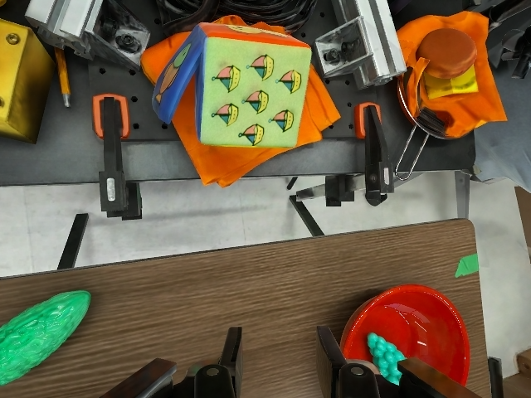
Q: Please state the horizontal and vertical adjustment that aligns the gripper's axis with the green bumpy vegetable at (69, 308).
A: Left: 16.7 cm and down: 1.8 cm.
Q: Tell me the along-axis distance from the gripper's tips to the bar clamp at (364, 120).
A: ~19.6 cm.
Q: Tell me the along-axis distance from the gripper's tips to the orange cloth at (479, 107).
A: ~23.0 cm.
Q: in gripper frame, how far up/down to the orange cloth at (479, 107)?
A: Up: 18.2 cm.
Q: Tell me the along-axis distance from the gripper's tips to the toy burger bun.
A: ~19.4 cm.
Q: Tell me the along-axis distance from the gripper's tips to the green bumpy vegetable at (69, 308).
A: ~10.0 cm.
